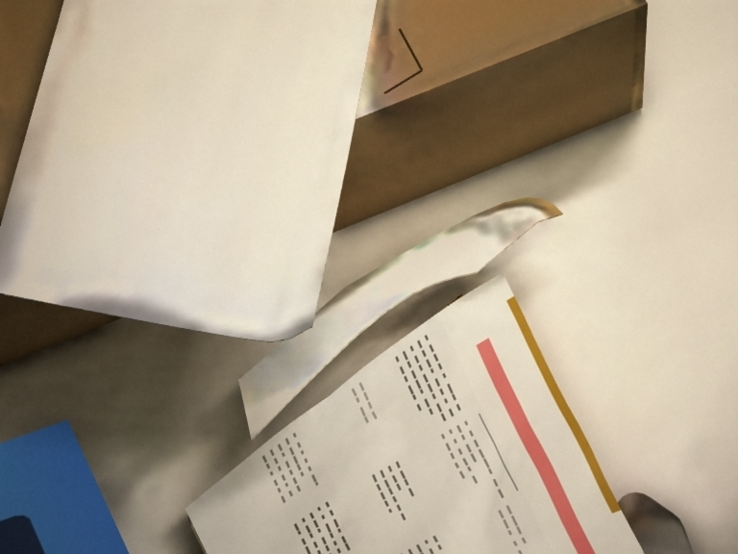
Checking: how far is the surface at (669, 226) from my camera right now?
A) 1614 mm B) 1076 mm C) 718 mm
B)
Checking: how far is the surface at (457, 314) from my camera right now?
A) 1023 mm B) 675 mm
A)
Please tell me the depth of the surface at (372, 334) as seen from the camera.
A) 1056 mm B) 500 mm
A)
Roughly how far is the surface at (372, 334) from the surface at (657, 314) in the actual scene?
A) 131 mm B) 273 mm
A)
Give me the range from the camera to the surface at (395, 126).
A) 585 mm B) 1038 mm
B)
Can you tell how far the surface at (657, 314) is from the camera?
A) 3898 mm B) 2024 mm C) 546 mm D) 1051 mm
D)
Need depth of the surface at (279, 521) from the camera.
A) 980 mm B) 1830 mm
A)
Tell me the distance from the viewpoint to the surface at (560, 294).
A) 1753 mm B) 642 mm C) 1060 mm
C)
